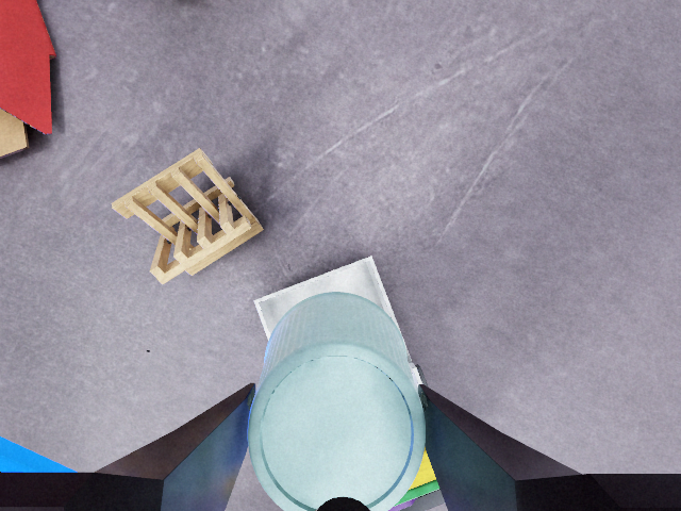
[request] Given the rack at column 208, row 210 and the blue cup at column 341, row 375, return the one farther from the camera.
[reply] The rack lies farther out.
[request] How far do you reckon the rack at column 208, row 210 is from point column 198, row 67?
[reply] ~15.4 cm
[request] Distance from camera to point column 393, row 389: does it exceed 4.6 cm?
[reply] Yes.
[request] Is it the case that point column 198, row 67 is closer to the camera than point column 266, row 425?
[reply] No.
